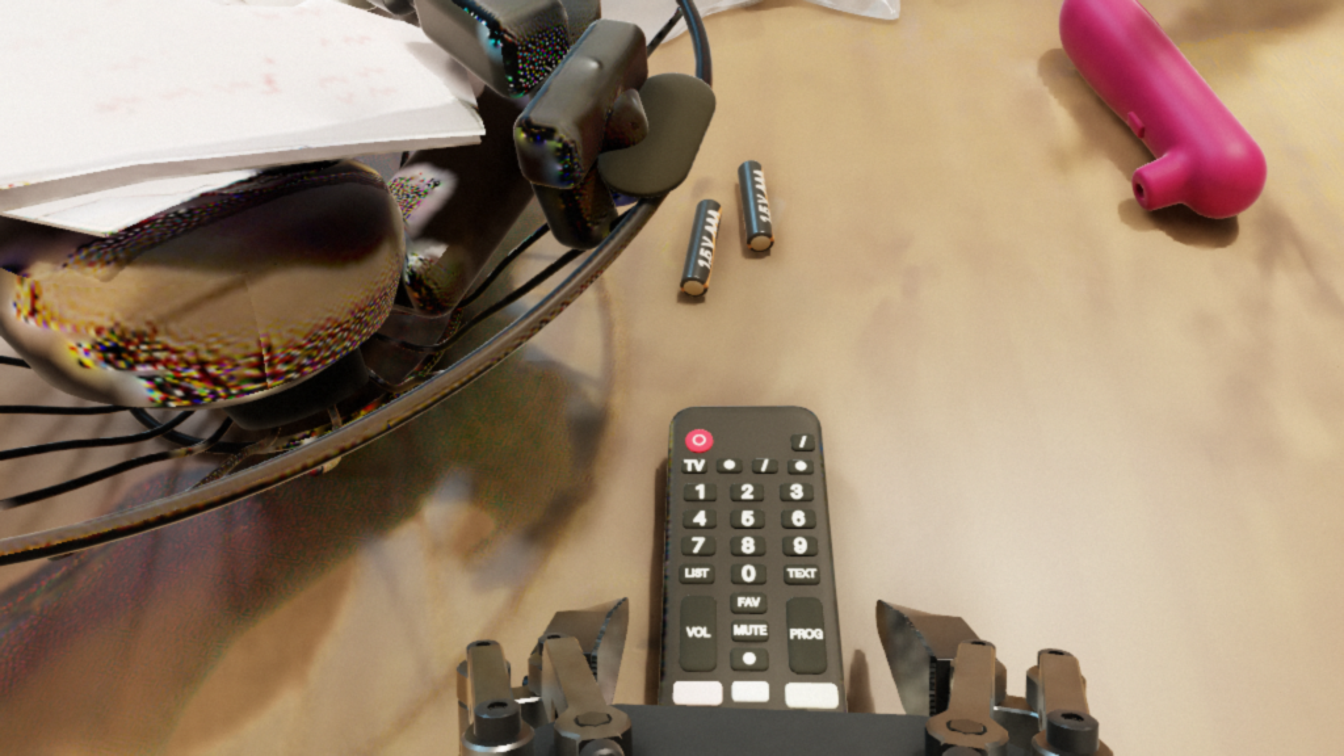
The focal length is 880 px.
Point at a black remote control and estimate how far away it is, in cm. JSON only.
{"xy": [713, 650], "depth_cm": 22.0}
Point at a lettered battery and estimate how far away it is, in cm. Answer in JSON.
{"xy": [746, 176], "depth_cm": 34.7}
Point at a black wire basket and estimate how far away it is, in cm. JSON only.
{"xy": [202, 495], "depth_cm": 15.8}
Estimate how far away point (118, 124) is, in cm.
17.0
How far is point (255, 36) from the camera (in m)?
0.20
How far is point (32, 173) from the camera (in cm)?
15.7
